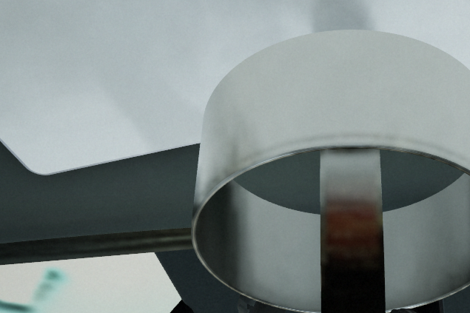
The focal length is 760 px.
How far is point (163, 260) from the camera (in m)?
0.704
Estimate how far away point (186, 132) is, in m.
0.286
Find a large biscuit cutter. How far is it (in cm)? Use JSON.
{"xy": [439, 257], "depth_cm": 20.9}
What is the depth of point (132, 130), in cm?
28.5
